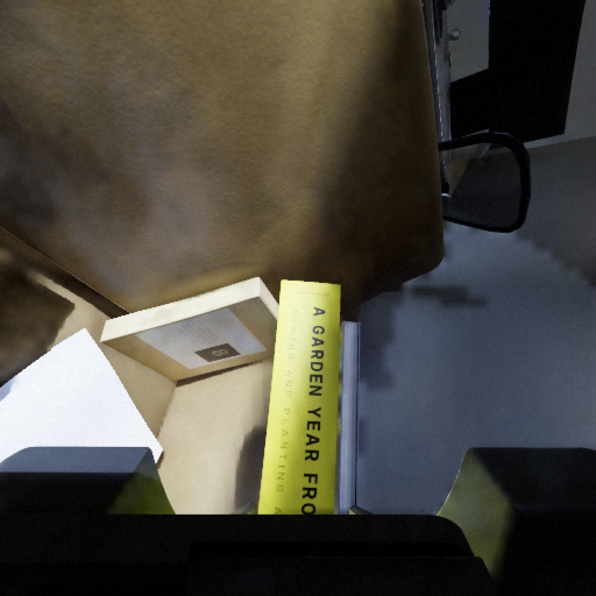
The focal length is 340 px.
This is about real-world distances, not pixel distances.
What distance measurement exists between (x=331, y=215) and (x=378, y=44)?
0.15 m

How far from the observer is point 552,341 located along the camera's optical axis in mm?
1519

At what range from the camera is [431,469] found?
145.2 centimetres

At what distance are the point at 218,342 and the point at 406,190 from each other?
315mm

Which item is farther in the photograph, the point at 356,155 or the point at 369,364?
the point at 369,364

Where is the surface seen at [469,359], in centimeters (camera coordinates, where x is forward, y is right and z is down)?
(162.5, 82.2, 29.2)

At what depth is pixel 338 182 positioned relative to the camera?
33.2cm

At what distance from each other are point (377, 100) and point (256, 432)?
431mm

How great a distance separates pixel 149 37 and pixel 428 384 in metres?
1.70

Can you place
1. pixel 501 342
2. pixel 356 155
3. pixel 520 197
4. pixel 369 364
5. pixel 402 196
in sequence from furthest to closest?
pixel 369 364
pixel 501 342
pixel 520 197
pixel 402 196
pixel 356 155

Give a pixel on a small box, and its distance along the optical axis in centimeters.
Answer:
(196,349), 49.3 centimeters

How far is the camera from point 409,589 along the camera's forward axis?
0.102 feet

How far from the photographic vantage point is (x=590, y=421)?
1.32 m

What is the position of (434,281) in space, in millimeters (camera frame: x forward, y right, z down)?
(1930, 777, -96)

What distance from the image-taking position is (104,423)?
412 mm

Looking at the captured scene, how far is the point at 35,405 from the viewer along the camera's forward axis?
33.2 centimetres

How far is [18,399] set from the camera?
321 millimetres

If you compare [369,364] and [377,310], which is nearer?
[369,364]
